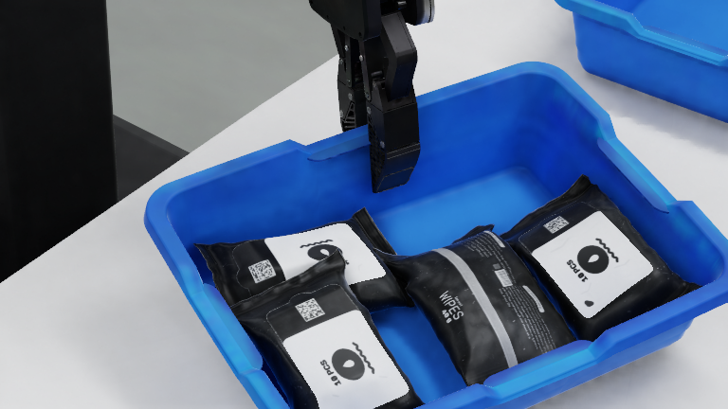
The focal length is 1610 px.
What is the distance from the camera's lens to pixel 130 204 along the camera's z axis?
1167 millimetres

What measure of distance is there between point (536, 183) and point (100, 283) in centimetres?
31.6

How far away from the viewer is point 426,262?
3.416 feet

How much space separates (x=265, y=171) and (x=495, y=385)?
0.220 m

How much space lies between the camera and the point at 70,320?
3.506ft

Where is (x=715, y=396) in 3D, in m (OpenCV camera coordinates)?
(0.224, 0.123, 1.027)

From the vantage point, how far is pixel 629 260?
3.376 ft

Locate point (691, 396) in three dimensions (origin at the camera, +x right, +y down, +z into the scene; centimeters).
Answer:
(20.9, 12.3, 102.7)

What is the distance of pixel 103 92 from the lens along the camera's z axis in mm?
1704

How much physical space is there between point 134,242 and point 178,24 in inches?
66.52

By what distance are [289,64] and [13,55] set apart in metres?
1.150

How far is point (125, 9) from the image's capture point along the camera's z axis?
9.228ft

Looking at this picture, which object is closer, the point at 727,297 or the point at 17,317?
the point at 727,297

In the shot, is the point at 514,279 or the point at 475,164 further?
the point at 475,164

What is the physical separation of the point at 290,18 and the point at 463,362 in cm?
187.0

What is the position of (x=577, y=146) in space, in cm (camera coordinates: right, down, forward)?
(14.7, -4.0, 110.6)

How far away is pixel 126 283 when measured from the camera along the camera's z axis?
1.099m

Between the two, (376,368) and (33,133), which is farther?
(33,133)

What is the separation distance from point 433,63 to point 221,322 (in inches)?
17.13

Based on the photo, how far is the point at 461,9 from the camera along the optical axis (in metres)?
1.388

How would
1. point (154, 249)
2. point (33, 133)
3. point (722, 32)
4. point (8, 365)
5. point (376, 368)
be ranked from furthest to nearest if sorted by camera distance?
point (33, 133), point (722, 32), point (154, 249), point (8, 365), point (376, 368)

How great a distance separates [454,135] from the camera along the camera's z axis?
1.113m

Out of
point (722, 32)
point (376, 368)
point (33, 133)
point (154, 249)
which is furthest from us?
point (33, 133)
